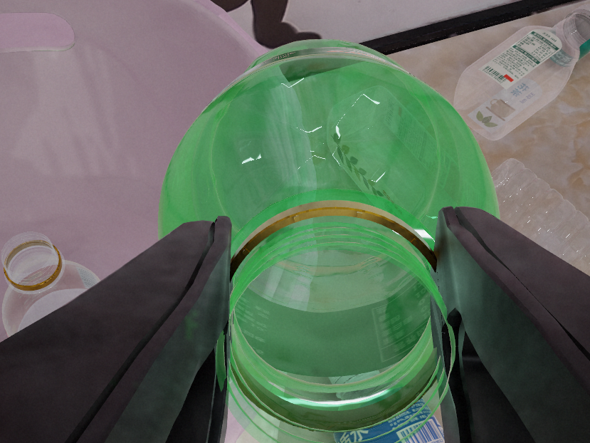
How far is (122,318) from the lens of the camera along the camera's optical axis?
0.061 metres

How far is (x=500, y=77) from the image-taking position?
2.129 ft

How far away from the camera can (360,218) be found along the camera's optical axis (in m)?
0.092

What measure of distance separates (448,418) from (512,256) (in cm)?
2.5

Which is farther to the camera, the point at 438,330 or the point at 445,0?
the point at 445,0

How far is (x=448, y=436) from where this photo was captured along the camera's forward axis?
0.289 feet

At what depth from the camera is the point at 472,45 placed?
753 millimetres

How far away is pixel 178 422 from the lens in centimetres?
8.3

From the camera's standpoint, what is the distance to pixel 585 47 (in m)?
0.699

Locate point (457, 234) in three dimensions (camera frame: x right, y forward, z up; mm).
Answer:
(17, 82, -1)

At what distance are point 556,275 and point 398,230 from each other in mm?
28

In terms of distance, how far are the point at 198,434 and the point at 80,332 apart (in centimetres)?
2.9

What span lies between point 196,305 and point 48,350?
1.4 centimetres

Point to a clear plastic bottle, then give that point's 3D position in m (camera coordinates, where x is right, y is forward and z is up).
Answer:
[521,73], at (0.187, 0.653, 0.122)

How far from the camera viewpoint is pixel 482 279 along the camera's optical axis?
0.069 meters

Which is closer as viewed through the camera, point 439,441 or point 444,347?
point 444,347

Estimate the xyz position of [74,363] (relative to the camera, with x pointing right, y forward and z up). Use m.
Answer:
(-0.015, 0.053, -0.010)

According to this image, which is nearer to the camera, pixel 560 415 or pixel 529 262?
pixel 560 415
